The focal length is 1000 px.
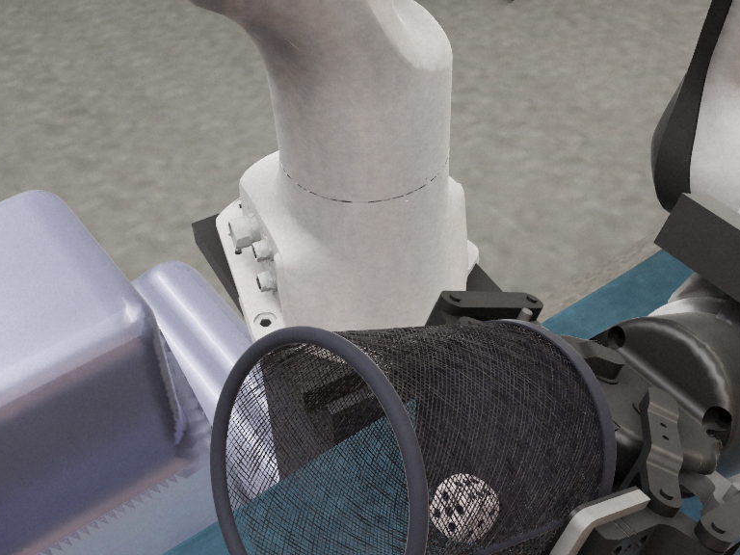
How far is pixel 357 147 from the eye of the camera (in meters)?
0.577

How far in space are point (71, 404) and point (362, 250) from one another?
0.828 ft

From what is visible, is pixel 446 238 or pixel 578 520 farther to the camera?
pixel 446 238

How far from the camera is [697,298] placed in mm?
452

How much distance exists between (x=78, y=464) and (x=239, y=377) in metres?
0.507

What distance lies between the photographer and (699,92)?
0.493 meters

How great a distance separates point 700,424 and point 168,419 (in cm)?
50.2

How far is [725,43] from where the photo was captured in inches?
18.38

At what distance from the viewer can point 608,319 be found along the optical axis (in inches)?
29.15

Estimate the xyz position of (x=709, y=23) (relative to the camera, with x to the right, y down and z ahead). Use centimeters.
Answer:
(15.9, -11.9, 46.9)

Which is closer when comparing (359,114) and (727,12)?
(727,12)

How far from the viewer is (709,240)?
41.9 centimetres

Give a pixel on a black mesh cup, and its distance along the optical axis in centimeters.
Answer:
(556, 438), 30.1 centimeters

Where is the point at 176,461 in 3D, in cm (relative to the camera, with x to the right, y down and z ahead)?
(-16.1, 15.3, 83.1)

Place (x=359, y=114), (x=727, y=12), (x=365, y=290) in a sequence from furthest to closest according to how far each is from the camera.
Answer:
(x=365, y=290), (x=359, y=114), (x=727, y=12)

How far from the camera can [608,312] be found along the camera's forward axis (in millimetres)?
745

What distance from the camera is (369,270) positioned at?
0.645 m

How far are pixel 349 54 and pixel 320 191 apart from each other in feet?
0.362
